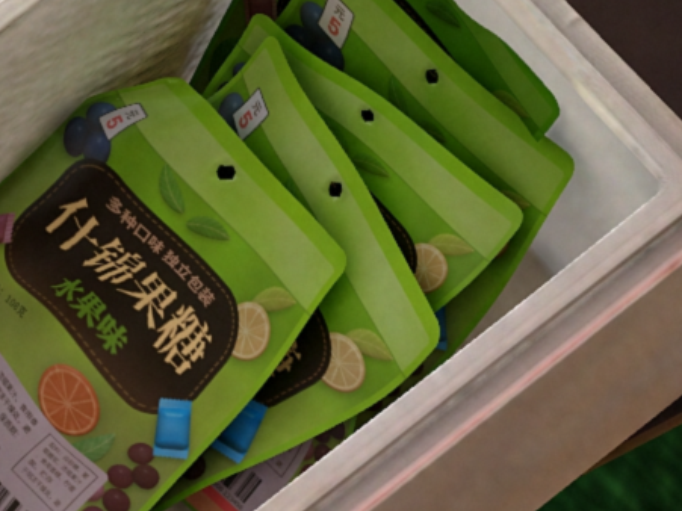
Measured from the camera, the green snack packet located at (59, 405) is 4.2 ft away.
Looking through the camera, pixel (275, 377) is about 4.2 ft away.
Relative to the camera, pixel (534, 502) sits at a depth of 4.3 ft.
The estimated distance from pixel (112, 201) to pixel (274, 383) is 0.3 ft.
